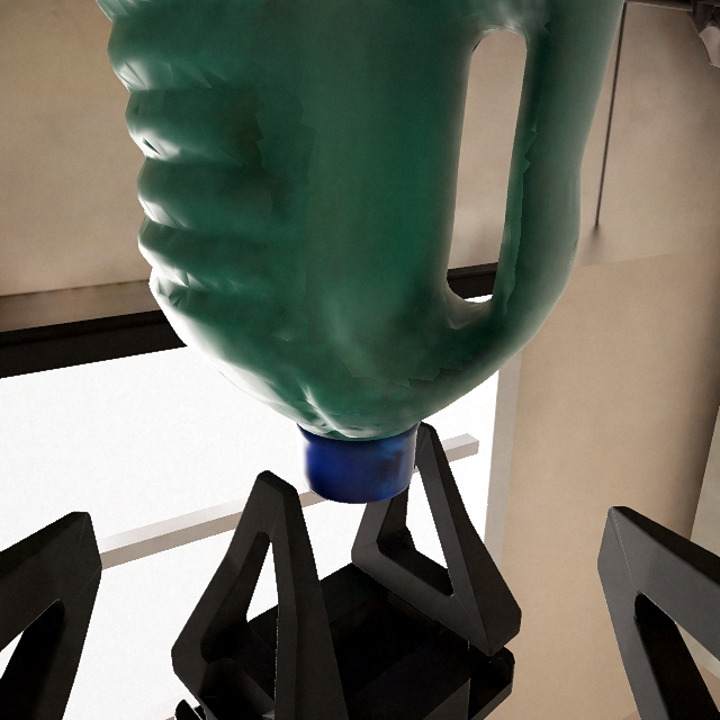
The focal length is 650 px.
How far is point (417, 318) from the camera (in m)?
0.147
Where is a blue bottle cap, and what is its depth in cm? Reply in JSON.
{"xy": [336, 467], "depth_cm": 16.7}
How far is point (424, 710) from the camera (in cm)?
19.3
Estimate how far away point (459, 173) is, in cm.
54.8
